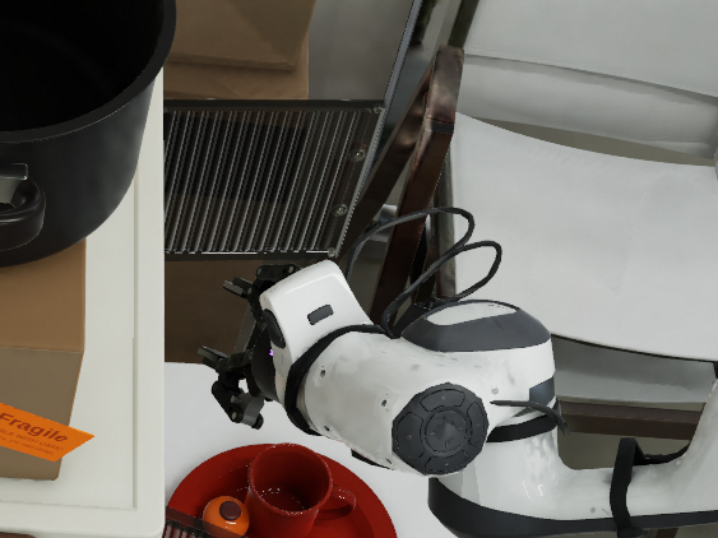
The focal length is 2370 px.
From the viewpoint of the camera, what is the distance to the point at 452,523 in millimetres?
1771

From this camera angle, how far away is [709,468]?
168.3cm

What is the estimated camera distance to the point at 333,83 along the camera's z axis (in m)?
3.504

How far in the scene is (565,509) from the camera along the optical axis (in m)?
1.750

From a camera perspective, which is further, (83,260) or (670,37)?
(670,37)

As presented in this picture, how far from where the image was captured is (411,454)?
5.481 ft

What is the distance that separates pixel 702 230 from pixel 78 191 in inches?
72.22

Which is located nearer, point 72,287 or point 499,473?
point 72,287

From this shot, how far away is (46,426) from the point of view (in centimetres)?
154.8

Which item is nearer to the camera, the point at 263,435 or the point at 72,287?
the point at 72,287

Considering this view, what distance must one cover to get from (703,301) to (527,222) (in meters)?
0.254

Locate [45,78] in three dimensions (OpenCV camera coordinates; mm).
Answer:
(-214, -130, 1614)

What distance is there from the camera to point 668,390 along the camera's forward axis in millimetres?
3201

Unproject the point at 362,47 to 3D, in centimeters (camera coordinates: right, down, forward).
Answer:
(0.6, -32.1, 344.4)

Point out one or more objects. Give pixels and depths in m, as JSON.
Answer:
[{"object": "red mug", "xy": [290, 468], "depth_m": 2.583}]

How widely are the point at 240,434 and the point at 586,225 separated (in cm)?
73.0

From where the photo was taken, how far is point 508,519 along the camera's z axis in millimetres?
1757

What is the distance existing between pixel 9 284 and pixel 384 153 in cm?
180.1
